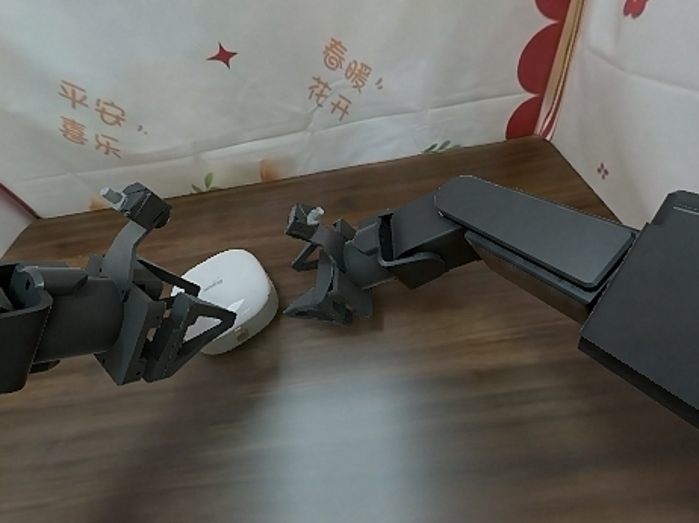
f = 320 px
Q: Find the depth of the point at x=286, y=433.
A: 14.0 inches.
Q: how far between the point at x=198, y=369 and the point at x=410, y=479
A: 10.5 inches.
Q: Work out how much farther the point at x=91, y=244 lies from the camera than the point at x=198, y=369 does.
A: 6.7 inches.
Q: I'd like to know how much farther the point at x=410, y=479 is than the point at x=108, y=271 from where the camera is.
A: 2.2 inches.
